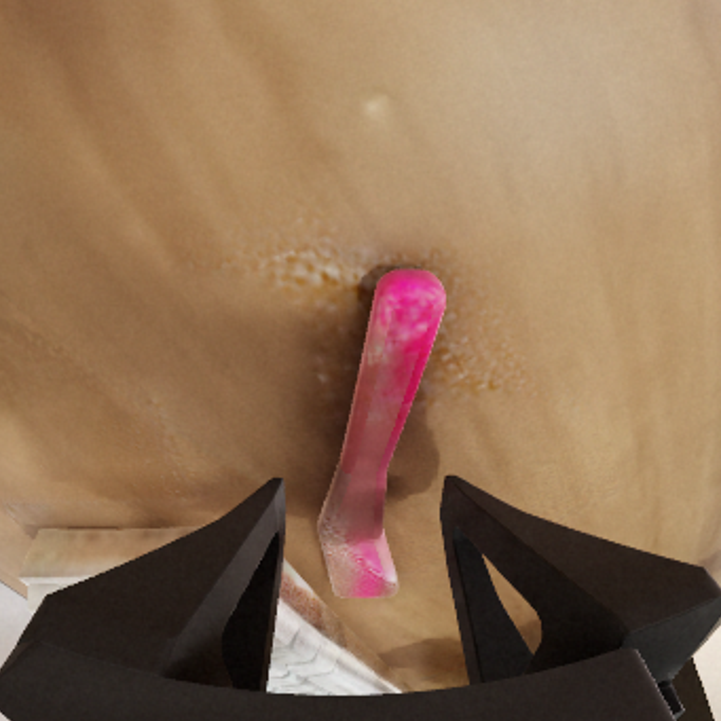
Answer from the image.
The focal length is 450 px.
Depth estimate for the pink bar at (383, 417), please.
approximately 3.9 inches
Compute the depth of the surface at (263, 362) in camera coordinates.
approximately 3.9 inches
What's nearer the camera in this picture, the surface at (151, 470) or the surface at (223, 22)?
the surface at (223, 22)
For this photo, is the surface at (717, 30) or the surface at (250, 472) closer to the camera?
the surface at (717, 30)
